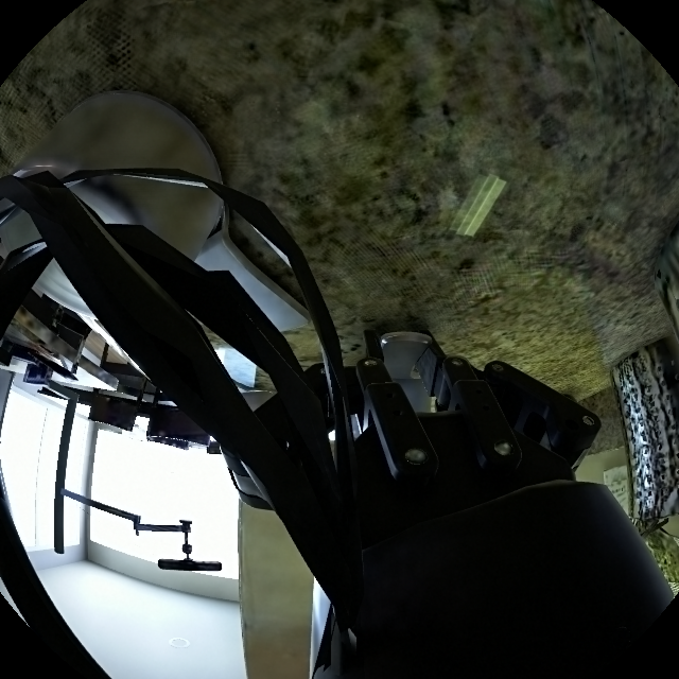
From this vantage point, how far off is pixel (644, 214) (mm)? Just the number.
Answer: 67
Work out which of pixel (392, 237) and pixel (395, 376) is closer to the camera.
Answer: pixel (392, 237)
Q: distance between pixel (579, 240) and pixel (644, 214) (mm)? Just the number.
Answer: 38
Work out how much farther pixel (648, 329) lies from the camera than pixel (579, 240) does. Report lengths in mm. Just the number.
Answer: 65
How far is pixel (402, 351) from me, looking through this camera (mm)? Just the number.
Answer: 146
I'd like the distance from the camera to pixel (335, 284). Report lengths in mm. Just the number.
Answer: 125
